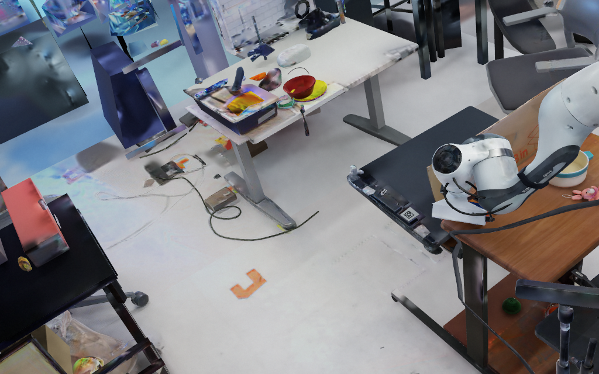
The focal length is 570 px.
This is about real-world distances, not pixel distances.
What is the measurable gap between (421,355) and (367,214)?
2.779ft

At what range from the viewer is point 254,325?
2.486 metres

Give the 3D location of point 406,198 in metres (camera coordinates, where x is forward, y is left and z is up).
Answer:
(1.913, -0.361, -0.038)

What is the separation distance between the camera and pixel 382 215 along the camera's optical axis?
282.2 centimetres

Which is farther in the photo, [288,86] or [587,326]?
[288,86]

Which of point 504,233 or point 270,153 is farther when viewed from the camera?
point 270,153

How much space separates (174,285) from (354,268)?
894 millimetres

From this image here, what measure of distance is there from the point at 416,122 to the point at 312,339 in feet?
5.090

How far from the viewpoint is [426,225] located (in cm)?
180.1

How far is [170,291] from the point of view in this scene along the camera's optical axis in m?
2.759

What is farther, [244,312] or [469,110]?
[244,312]

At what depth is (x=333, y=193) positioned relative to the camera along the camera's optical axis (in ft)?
9.950

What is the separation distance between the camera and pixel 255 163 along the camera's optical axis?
340.4cm

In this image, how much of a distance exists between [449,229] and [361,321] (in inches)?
34.46

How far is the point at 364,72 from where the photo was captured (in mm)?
2750

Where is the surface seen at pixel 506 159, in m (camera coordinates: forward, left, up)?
(1.252, -0.455, 0.061)

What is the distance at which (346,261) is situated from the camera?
264.4 cm
